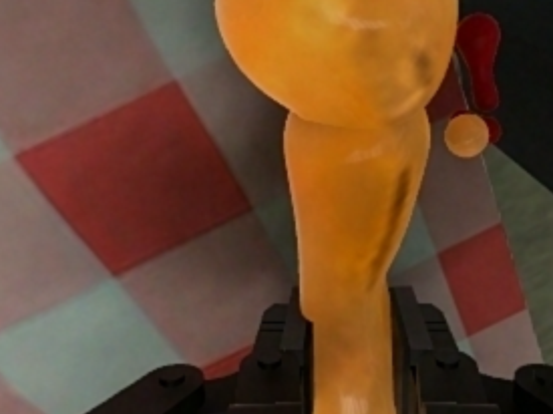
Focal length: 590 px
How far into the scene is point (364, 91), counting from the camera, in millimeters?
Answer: Looks like 99 mm.
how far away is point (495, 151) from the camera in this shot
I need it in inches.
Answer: 39.9 in.
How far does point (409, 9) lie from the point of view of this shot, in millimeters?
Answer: It's about 91 mm away.
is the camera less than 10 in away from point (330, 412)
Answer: Yes.
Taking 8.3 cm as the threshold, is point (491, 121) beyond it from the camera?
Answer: Yes.
